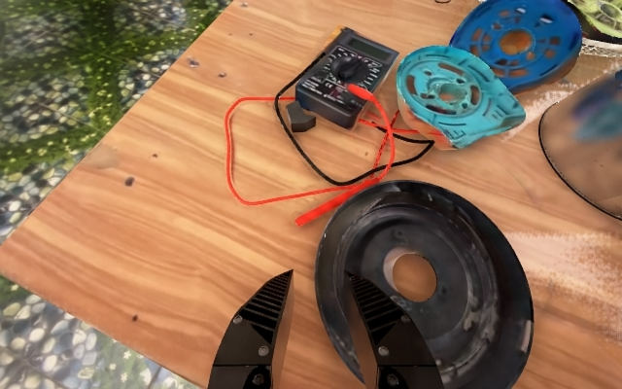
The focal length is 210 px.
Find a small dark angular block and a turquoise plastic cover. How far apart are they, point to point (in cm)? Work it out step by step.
Small dark angular block: at (305, 123), depth ~ 21.2 cm
Turquoise plastic cover: at (446, 86), depth ~ 22.4 cm
Offset in the image plane ~ 15.9 cm
Depth offset = 22.4 - 21.2 = 1.2 cm
Straight-line distance = sqrt(offset in the image plane**2 + depth offset**2) = sqrt(15.9**2 + 1.2**2) = 15.9 cm
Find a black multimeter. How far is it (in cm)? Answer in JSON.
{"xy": [373, 63], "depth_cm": 23.4}
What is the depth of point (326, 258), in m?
0.171
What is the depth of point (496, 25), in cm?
25.3
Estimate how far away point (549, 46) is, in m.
0.237
